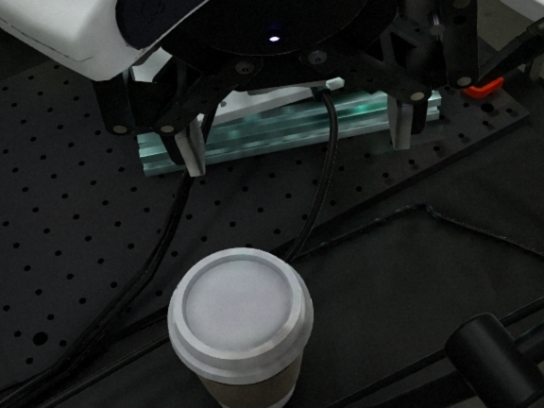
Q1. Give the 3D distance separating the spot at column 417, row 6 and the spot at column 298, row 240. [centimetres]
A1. 30.5 cm

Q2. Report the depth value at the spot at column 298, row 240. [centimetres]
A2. I'd say 56.4 cm.

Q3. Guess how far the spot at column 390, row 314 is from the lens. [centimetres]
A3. About 58.0 cm from the camera.

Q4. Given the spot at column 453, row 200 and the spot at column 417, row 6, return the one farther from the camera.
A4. That's the spot at column 453, row 200.

